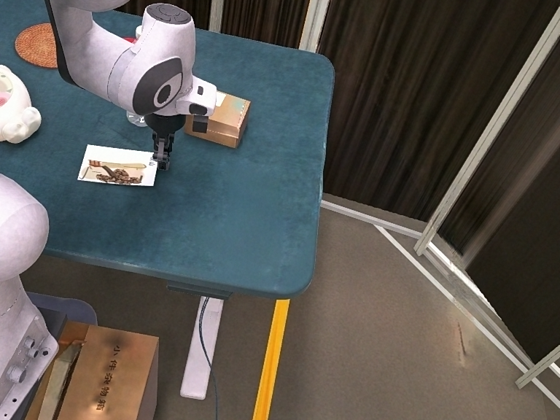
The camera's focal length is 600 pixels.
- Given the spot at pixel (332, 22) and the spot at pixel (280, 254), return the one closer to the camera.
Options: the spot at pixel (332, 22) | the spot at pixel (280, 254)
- the spot at pixel (280, 254)
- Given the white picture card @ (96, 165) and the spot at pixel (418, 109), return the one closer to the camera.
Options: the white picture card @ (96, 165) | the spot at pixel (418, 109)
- the white picture card @ (96, 165)
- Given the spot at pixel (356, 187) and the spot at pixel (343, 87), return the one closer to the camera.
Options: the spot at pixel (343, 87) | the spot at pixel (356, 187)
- the spot at pixel (343, 87)
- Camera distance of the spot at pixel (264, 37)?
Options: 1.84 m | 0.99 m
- 1.84 m
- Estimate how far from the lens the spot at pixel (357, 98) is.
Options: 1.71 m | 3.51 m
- 1.71 m
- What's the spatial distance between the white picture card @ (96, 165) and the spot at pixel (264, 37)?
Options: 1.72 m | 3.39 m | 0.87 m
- 0.87 m
